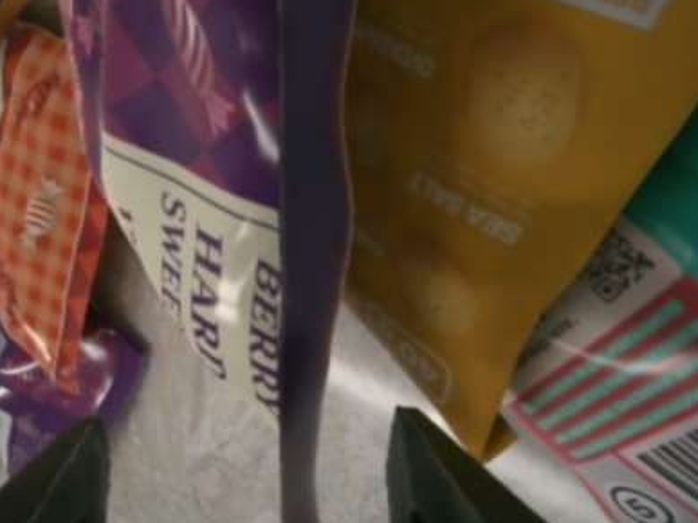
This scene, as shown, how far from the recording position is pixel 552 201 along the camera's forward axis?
0.098 metres

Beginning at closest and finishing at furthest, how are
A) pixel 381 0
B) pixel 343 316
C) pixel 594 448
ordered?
pixel 381 0
pixel 594 448
pixel 343 316

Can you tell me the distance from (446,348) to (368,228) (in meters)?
0.027

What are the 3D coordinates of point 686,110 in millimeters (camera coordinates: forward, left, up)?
(88, -42, 19)

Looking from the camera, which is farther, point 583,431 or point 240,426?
point 240,426

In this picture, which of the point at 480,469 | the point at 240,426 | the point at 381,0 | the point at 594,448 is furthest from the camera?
the point at 240,426

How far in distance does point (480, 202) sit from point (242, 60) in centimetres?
4.3

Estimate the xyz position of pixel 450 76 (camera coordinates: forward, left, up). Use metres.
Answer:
(0.099, -0.015, 0.028)

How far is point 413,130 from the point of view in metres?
0.107

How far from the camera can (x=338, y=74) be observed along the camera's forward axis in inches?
3.00

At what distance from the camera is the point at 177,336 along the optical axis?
0.763ft

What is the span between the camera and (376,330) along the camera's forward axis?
0.137 meters

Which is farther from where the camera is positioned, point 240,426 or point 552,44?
point 240,426

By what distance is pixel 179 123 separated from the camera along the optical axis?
0.356 feet

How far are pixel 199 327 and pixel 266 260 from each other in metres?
0.026

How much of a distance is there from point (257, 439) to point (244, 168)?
14.1 centimetres

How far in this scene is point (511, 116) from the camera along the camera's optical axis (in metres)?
0.095

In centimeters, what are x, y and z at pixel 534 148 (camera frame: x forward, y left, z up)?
(9.6, -2.6, 1.6)

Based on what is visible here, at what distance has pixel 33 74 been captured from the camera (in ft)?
0.736

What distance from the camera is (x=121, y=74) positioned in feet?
0.377

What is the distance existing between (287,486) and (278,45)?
65 mm

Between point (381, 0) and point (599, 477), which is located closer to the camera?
point (381, 0)
